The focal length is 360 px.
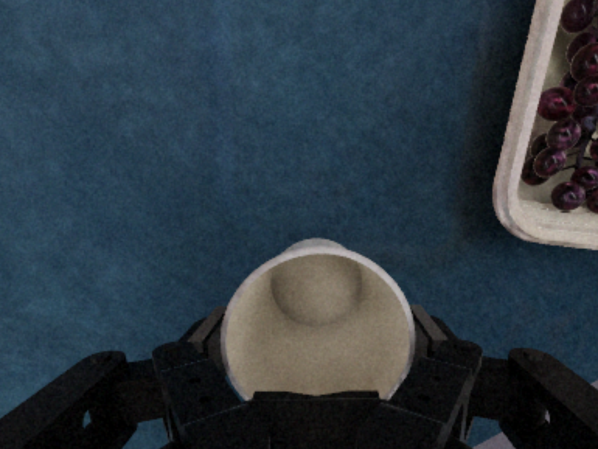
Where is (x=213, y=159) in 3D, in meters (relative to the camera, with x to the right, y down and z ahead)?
(-0.054, -0.040, 0.249)

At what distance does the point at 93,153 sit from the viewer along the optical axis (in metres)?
0.25

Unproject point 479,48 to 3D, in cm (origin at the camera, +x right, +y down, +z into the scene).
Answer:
(11.2, -10.4, 23.1)

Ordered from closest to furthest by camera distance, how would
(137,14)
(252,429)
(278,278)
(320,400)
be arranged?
(252,429) < (320,400) < (278,278) < (137,14)

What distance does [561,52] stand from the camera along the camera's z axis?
22.7 cm

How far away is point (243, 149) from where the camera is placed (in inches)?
9.71

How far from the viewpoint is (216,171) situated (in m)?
0.25

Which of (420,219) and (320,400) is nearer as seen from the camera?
(320,400)

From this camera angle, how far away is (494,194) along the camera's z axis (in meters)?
0.19

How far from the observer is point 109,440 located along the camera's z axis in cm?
9.3

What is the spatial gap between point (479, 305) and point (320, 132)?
16.7cm

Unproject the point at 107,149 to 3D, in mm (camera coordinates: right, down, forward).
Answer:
(-123, -45, 252)

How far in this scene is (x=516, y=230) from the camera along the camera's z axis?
18.9 cm

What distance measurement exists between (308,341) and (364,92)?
15.8cm

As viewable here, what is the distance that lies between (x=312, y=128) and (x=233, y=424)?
20.8 centimetres

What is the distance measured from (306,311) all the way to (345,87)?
14.2 centimetres

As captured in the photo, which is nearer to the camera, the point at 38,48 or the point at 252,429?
the point at 252,429

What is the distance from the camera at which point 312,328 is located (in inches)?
7.90

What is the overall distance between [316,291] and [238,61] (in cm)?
14.9

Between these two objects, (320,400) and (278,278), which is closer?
(320,400)

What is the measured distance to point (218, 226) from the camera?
0.831ft

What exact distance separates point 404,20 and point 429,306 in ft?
0.60

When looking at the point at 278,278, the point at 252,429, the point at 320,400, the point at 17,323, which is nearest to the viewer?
the point at 252,429
